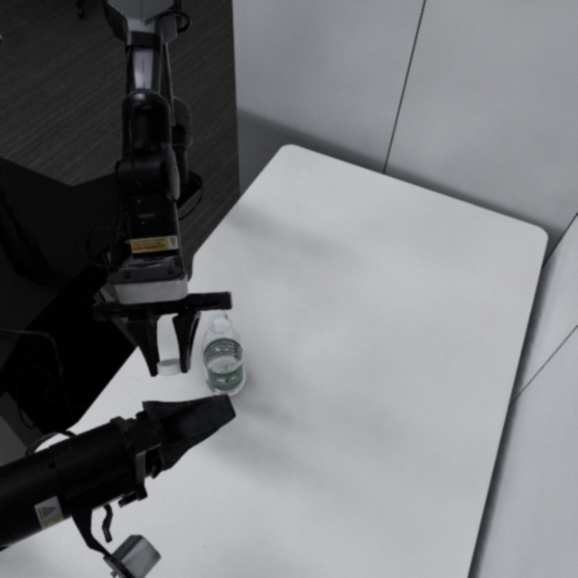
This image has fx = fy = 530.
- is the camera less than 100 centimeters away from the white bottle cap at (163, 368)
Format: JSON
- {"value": true}
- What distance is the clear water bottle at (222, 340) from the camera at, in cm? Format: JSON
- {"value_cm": 70.7}
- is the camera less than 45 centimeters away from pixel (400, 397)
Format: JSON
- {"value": false}
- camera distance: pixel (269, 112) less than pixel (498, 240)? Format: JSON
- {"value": false}
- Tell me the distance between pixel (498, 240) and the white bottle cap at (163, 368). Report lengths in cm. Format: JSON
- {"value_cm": 73.4}
